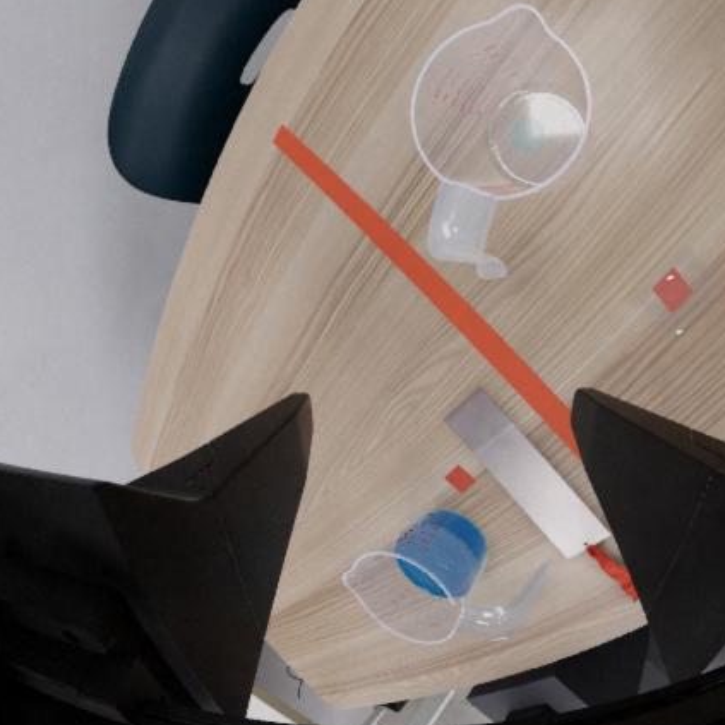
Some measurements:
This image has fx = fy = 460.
Identify the one closer to the camera: the silver metal plate seen at (468, 419) or the empty clear measuring cup seen at (503, 98). Reply in plain English. Going with the empty clear measuring cup.
distance from camera to the spot at (592, 196)? Roughly is fine. Reply in plain English. The spot at (592, 196) sits about 9 inches away.
Find the depth of the spot at (566, 419). Roughly is fine. Reply in plain English. Approximately 11 inches.
Looking at this photo, what's the depth of the spot at (108, 185)? Roughly is fine. Reply in plain English. 33 inches, roughly.
What is the true 3D distance from the silver metal plate seen at (468, 419) to the spot at (247, 432)? Roughly is fine. Reply in plain English. The distance is about 11 inches.
Compute the depth of the spot at (96, 168) in camera coordinates. Roughly is fine. Reply in plain English. About 32 inches.
Is the spot at (257, 125) farther from the camera than the spot at (247, 432)? Return a boolean. True
If you measured straight from the empty clear measuring cup seen at (503, 98) to the spot at (592, 196) with a ruler, what would you get? Roughly is fine. Reply in plain English. I get 3 inches.
